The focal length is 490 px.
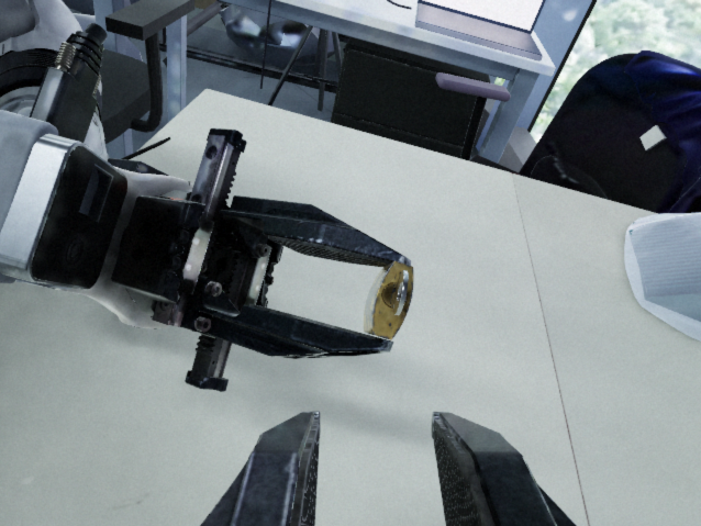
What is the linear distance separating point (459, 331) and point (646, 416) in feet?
0.486

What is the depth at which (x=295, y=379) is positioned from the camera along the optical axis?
0.324 metres

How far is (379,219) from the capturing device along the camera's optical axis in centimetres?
48.5

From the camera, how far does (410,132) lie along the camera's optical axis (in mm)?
1499

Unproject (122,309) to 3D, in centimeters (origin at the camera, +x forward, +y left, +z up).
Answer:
(20.1, 9.2, -1.9)

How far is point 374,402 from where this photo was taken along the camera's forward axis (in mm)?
324

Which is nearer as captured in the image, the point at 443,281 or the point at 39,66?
the point at 39,66

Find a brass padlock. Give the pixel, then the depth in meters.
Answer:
(386, 292), 0.157 meters

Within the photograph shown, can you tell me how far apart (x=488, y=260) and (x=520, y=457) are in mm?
417

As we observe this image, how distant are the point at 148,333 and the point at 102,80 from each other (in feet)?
3.552

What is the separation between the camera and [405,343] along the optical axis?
1.212 ft

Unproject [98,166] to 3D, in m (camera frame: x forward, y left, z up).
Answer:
(0.155, 0.079, 0.030)

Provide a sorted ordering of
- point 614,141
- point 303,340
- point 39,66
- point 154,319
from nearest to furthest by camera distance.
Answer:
1. point 303,340
2. point 154,319
3. point 39,66
4. point 614,141

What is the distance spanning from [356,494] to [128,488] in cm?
12.0

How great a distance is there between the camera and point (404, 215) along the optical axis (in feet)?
1.639

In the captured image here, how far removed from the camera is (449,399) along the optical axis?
1.113 feet

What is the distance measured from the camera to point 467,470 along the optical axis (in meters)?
0.070

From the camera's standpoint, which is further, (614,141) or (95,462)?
(614,141)
